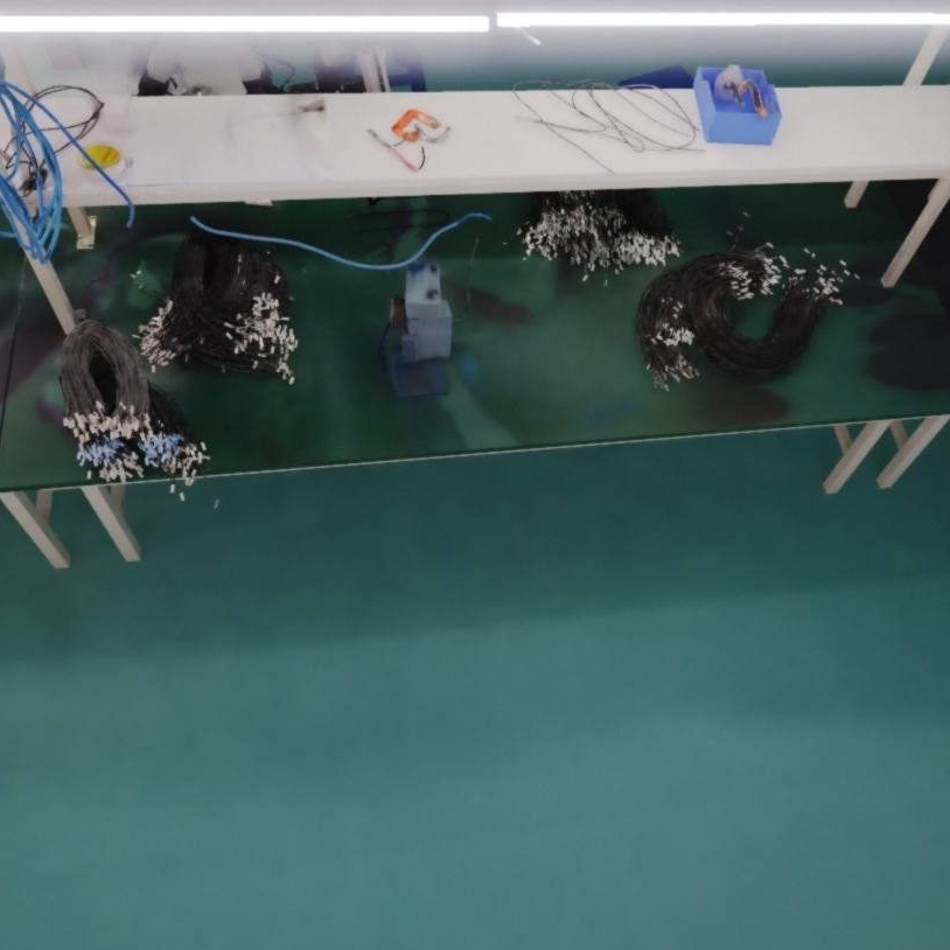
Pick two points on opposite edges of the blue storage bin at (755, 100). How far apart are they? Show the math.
True size ≈ 20.6 cm
Opposite edges: (696, 104), (780, 108)
Apparent size = √((780 − 696)² + (108 − 104)²) = 84 px
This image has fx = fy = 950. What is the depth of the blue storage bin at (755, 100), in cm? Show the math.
Depth = focal length × true size ÷ apparent size = 950 × 20.6 ÷ 84 = 233.0 cm
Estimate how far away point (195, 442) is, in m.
2.15
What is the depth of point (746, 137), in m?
2.28
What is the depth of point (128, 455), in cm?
210.9
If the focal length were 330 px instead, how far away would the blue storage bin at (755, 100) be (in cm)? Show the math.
Depth = focal length × true size ÷ apparent size = 330 × 20.6 ÷ 84 = 80.9 cm
